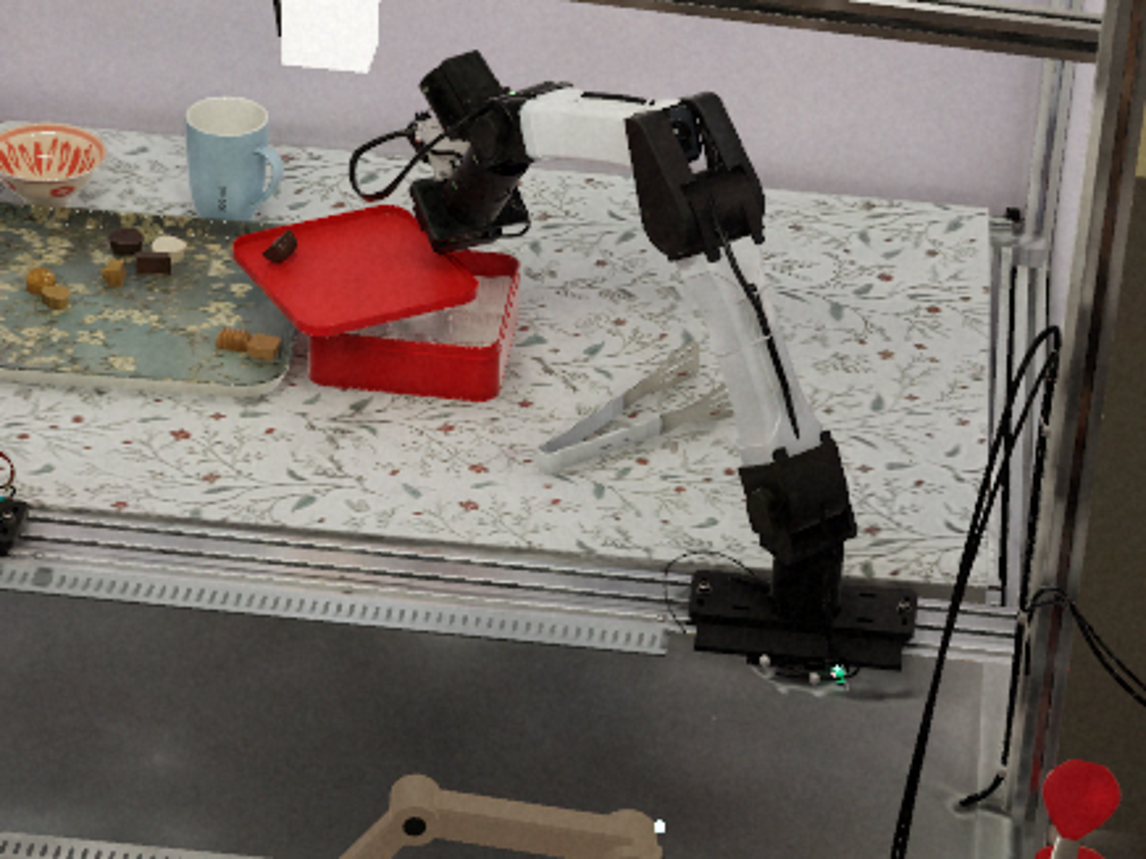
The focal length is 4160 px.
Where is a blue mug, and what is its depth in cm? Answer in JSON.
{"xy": [232, 166], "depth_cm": 414.8}
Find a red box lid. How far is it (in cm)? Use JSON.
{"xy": [390, 282], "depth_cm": 394.8}
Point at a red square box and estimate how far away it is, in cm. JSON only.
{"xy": [358, 369], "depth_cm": 394.5}
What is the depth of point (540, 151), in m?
3.737
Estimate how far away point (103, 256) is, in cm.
411.5
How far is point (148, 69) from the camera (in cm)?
435.6
